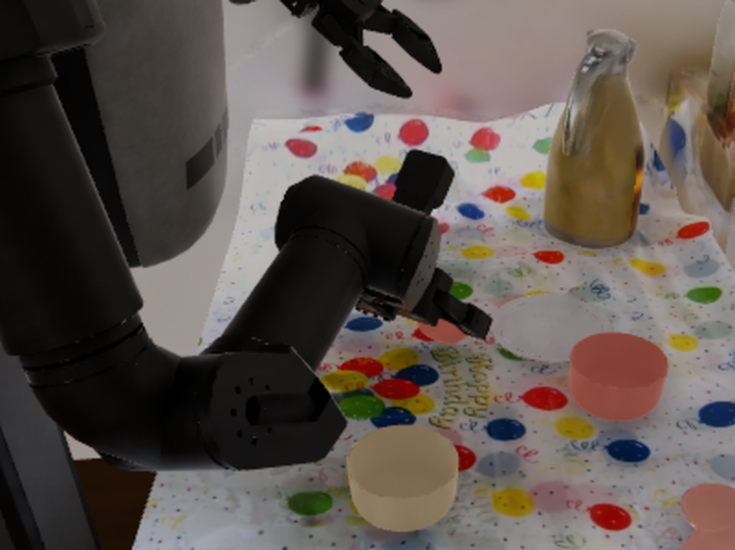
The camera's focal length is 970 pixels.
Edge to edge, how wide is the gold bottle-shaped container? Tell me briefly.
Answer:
Around 12.1 cm across.
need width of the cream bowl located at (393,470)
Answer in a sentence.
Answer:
I'd estimate 10.1 cm.
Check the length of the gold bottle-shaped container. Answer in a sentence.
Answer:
It measures roughly 28.5 cm.
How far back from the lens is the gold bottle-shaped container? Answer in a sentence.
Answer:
I'd say 128.3 cm.
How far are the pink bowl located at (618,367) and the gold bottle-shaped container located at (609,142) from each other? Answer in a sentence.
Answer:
It's about 33.4 cm.
